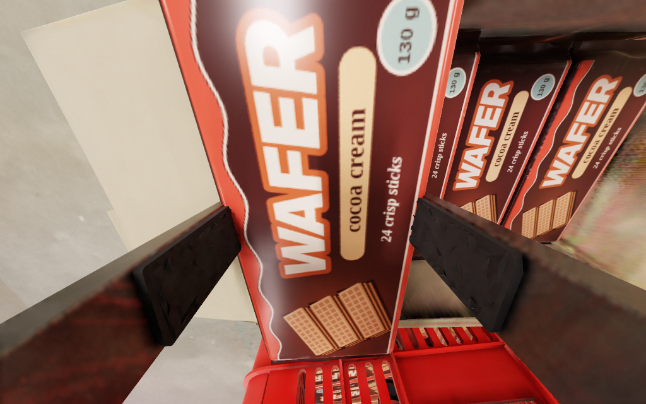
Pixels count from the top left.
Q: What depth would a depth sensor at the camera report for the spot at pixel (270, 315)?
A: 11.0 cm
Q: How far off is the wafer pack at pixel (546, 181) from whoever took this picture?
A: 20.3 cm
Q: How much greater is the camera distance to the spot at pixel (479, 396) than to the spot at pixel (426, 81)?
A: 9.1 cm
Q: Give the depth of the spot at pixel (74, 89) relative to the camera.
A: 10.9 cm
Q: Quick one: the spot at pixel (279, 132) nearer the lens than the spot at pixel (369, 292)?
A: yes
Q: How far back from the lens is the spot at pixel (424, 345)?
A: 18.9 cm
Q: Using depth, how far is the spot at pixel (479, 396) from the wafer pack at pixel (546, 181)?
A: 21.0 cm
Q: What's the spatial distance between the spot at pixel (424, 345) and the spot at pixel (369, 292)?
A: 14.3 cm
